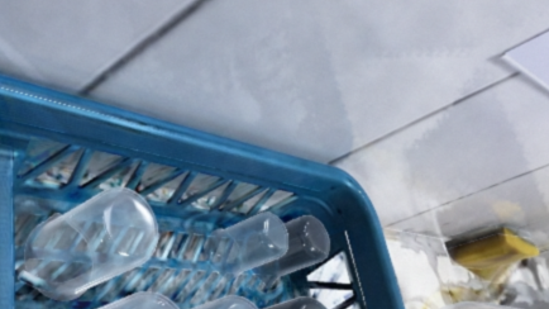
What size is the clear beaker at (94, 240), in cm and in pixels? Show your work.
Real size ≈ 6.9 cm
Opposite edges: (31, 273), (152, 211)
Size in the image = √((152 - 31)² + (273 - 211)²) = 136 px
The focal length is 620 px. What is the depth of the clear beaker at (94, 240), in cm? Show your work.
Depth = focal length · real size / size in the image = 620 · 6.9 / 136 = 31.5 cm
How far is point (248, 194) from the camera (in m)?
0.409
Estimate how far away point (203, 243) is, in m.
0.410
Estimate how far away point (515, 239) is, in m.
0.686
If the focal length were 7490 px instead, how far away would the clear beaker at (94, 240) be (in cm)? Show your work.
Depth = focal length · real size / size in the image = 7490 · 6.9 / 136 = 380.0 cm
